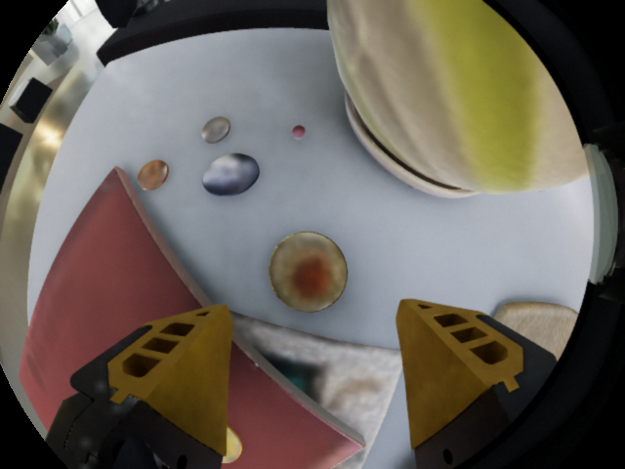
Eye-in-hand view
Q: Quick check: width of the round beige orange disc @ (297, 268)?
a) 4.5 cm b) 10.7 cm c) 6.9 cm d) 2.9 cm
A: a
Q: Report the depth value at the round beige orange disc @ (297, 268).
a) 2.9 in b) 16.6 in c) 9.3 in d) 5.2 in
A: d
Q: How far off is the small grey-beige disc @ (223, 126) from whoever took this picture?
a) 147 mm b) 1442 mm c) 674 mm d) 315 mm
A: a
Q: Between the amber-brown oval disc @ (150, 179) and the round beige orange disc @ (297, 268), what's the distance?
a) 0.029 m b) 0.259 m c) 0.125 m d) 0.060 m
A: c
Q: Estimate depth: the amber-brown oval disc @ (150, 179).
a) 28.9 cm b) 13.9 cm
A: b
